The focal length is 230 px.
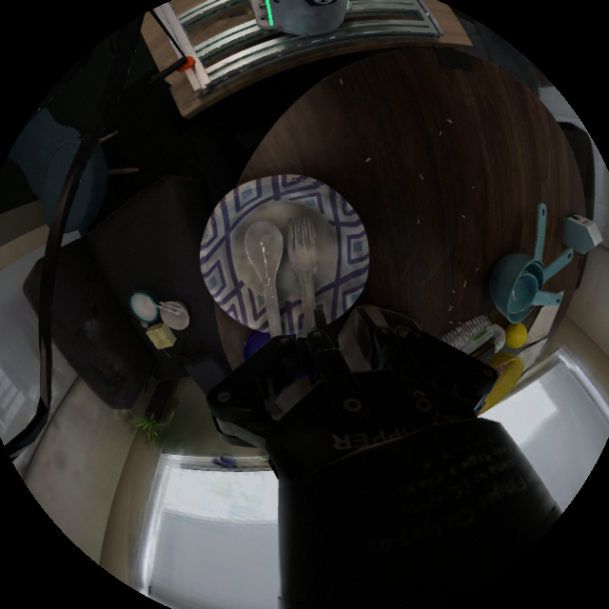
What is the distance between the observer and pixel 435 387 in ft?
0.268

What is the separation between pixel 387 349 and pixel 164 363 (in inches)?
59.56

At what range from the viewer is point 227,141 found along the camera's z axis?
963mm

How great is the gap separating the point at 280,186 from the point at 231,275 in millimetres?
100

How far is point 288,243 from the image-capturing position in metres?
0.194

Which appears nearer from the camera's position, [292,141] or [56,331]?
[292,141]

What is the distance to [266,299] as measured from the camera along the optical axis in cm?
21.0

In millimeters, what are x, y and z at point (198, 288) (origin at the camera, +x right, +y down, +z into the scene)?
(-497, -73, 992)

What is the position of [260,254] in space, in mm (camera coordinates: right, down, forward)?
(-42, -47, 210)

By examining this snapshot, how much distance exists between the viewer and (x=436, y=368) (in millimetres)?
107

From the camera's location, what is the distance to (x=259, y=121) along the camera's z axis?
2.731ft

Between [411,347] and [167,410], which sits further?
[167,410]

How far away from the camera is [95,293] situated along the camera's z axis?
831 millimetres

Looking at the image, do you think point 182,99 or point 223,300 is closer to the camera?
point 223,300

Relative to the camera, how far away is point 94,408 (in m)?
0.899

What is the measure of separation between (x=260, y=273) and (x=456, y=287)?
24.1 cm

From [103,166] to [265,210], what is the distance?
3.807ft
